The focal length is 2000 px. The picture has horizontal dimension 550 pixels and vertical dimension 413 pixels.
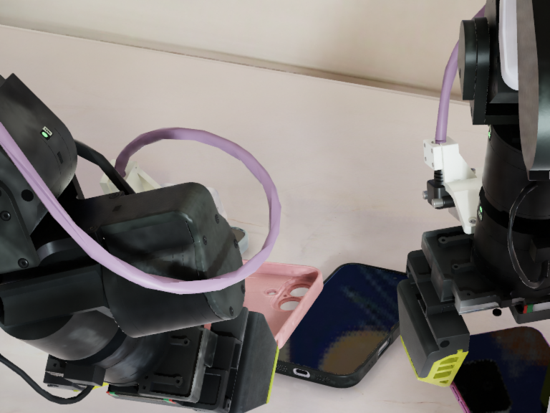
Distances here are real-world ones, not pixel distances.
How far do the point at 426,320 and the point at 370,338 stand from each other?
18.8 centimetres

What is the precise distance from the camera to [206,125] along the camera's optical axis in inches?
67.59

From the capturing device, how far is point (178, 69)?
5.993 feet

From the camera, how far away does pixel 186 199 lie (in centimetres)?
103.1

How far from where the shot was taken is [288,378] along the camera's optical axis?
4.420 ft

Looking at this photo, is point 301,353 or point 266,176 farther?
point 301,353

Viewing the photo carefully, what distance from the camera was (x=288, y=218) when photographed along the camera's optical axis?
155.8cm

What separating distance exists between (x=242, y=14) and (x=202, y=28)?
46 mm

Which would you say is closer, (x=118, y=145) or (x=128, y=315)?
(x=128, y=315)

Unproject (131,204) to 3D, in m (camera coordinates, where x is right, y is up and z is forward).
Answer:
(-0.075, 0.001, 1.046)

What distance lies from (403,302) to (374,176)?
16.83 inches

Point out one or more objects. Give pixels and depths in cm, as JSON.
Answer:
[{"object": "black phone case", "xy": [314, 376], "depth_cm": 133.7}]

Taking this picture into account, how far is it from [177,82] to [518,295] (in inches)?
27.59

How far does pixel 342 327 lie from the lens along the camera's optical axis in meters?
1.387

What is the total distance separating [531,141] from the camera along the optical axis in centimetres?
81.2

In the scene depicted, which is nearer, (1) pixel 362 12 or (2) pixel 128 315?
(2) pixel 128 315

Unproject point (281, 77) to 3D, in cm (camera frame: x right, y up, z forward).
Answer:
(0.6, 11.7, 180.9)

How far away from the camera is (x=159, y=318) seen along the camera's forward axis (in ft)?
3.410
